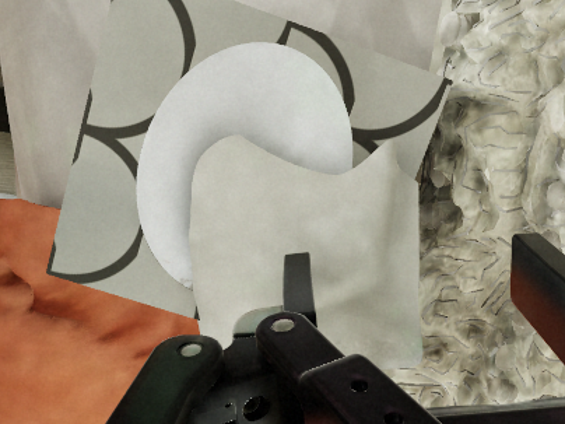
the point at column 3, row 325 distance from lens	32.6 cm
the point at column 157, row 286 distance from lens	20.4 cm
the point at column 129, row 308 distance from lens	33.3 cm
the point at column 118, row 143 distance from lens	18.9 cm
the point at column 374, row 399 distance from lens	8.5 cm
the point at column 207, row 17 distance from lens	17.8 cm
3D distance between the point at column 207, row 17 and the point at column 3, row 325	23.5 cm
